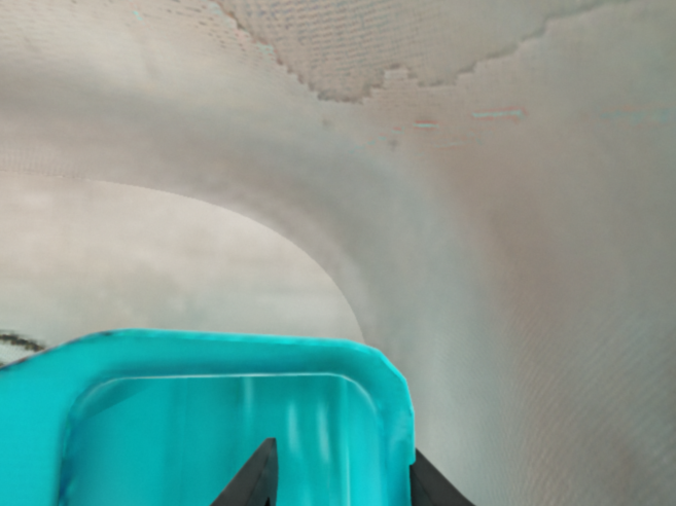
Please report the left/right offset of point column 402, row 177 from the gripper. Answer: The sideways correction needed to align the end effector with point column 402, row 177 is 2.5 cm right.
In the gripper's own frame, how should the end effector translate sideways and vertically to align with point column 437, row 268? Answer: Aligning the claw with point column 437, row 268 in the gripper's own frame takes 4.0 cm right and 4.7 cm up.
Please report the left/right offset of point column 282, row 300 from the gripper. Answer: The sideways correction needed to align the end effector with point column 282, row 300 is 2.0 cm left.
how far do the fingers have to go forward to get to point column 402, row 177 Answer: To be level with point column 402, row 177, the gripper must still advance 4.2 cm.
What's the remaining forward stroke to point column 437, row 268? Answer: Projected onto the approach axis, the distance from the fingertips to point column 437, row 268 comes to 3.8 cm.
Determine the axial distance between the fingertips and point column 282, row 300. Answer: To be level with point column 282, row 300, the gripper must still advance 4.7 cm.
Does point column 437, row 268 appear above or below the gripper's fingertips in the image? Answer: In the image, point column 437, row 268 is above the gripper's fingertips.
